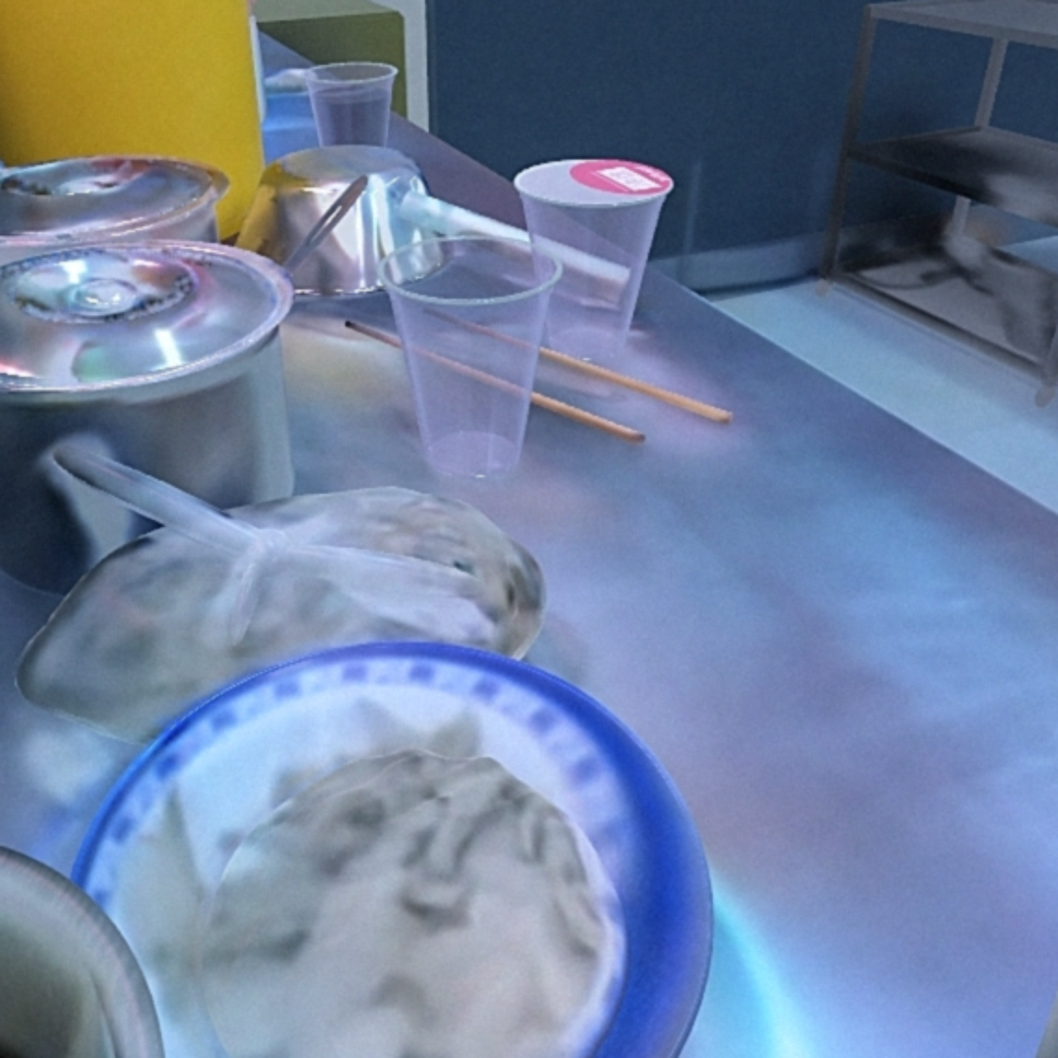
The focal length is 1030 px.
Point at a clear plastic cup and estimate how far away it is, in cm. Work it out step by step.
Pixel: (598, 288)
Endpoints: (593, 159), (593, 359)
Span in the image = 359 - 159 = 200 px
Real span ≈ 13.3 cm
Distance = focal length * real span / span in the image = 1030 * 13.3 / 200 = 68.5 cm
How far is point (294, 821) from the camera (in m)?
0.32
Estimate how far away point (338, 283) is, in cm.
79.3
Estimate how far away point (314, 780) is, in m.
0.35
